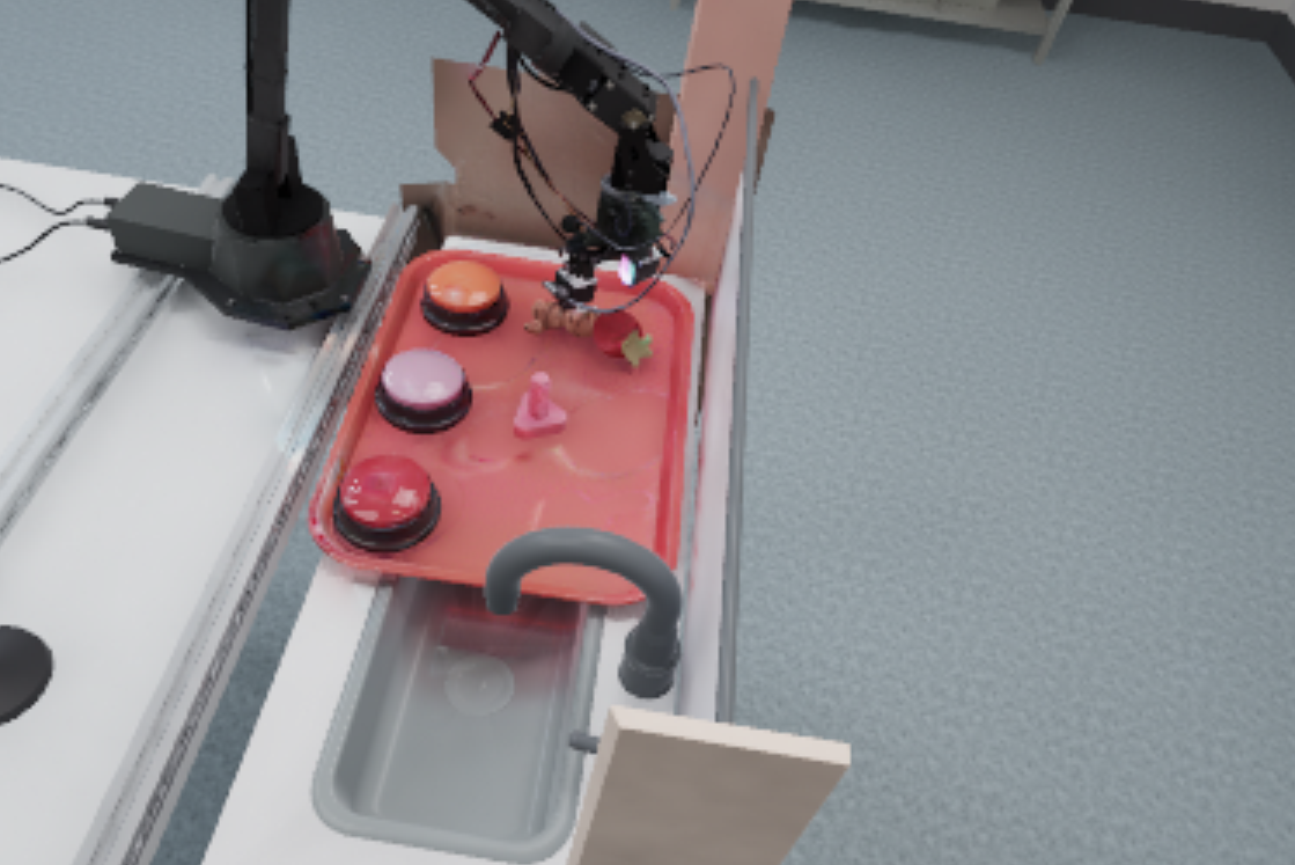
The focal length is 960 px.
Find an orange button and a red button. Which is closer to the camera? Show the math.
Orange button: at (449, 293), depth ≈ 92.7 cm
Red button: at (387, 491), depth ≈ 76.0 cm
Compare the depths: 76.0 < 92.7
Closer to the camera: red button
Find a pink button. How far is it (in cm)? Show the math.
Position in the image: (421, 380)
Opposite edges: (374, 392), (471, 392)
Apparent span = 471 - 374 = 97 px
Actual span ≈ 8.4 cm
Depth = focal length · actual span / apparent span = 960 · 8.4 / 97 = 83.1 cm
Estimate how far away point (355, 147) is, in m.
2.47
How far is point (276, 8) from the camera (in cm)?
71.4
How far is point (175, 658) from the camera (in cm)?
66.8
